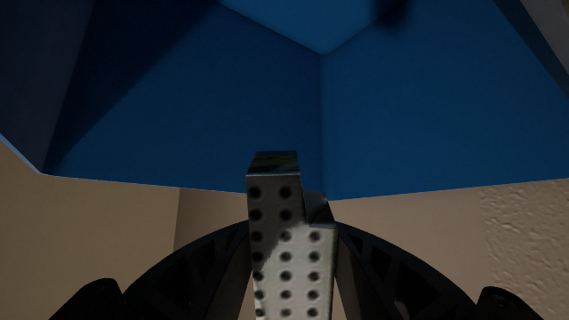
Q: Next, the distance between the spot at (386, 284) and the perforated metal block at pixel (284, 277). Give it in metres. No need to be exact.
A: 0.04 metres
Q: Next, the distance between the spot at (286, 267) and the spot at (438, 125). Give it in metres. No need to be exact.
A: 0.28 metres
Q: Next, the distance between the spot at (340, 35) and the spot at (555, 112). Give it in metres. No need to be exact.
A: 0.29 metres
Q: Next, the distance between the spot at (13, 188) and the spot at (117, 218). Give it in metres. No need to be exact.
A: 0.40 metres
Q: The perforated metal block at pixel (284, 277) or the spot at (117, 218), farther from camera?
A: The spot at (117, 218)
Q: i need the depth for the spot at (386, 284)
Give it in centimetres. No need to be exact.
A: 7 centimetres
